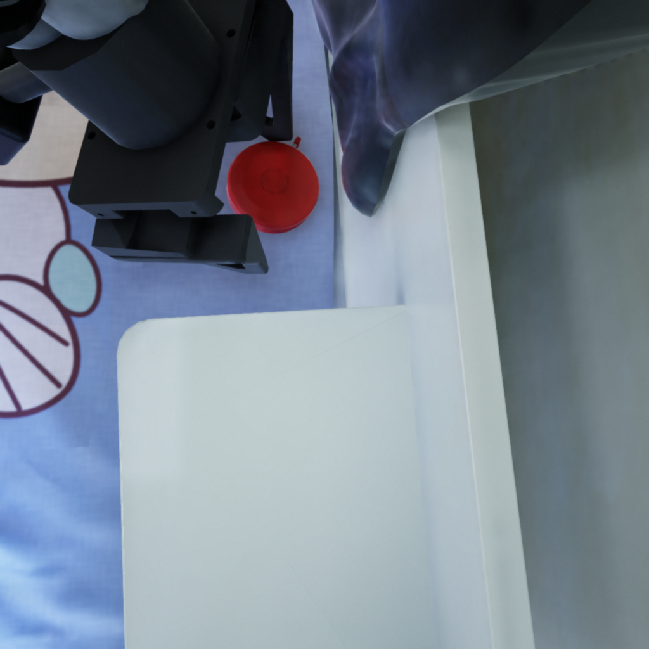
Let me know the depth of the spot at pixel 582,616. -> Approximately 0.245 m.
Let me know the depth of the spot at pixel 546,190. -> Approximately 0.268 m.
Let me know the depth of the red tape measure at 273,183. -> Approximately 0.313 m.
Let me know the depth of the spot at pixel 107,560. -> Approximately 0.282 m.
Let me know the depth of the spot at pixel 211,590. -> Approximately 0.175 m.
Let me know the depth of the spot at pixel 186,199. -> Approximately 0.204 m.
How far does the camera sit from the spot at pixel 378,584? -> Approximately 0.182 m.
